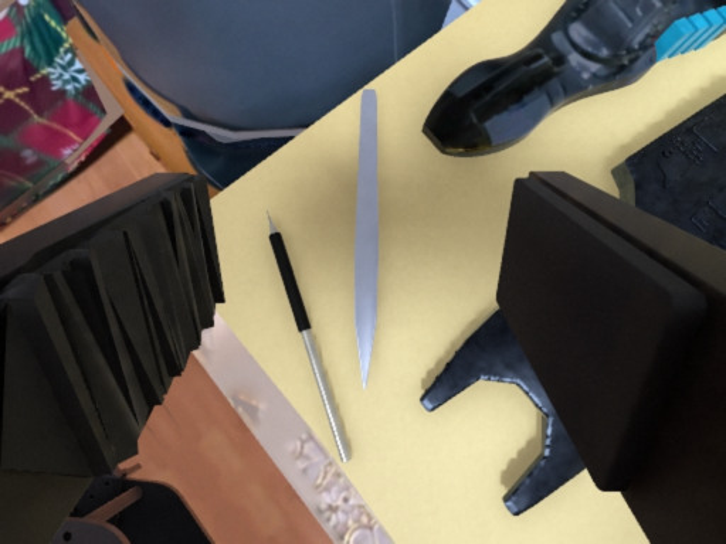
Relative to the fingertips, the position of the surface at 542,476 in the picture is lower.
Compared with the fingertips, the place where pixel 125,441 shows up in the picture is lower.
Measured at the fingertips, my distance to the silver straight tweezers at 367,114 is 15.1 cm.
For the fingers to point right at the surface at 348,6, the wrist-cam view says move up.
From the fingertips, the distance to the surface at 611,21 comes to 20.6 cm.
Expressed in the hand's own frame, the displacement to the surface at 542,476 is 7.5 cm right, 12.0 cm down and 3.7 cm forward.
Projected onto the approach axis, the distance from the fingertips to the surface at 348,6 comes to 31.0 cm.
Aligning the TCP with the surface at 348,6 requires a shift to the left.
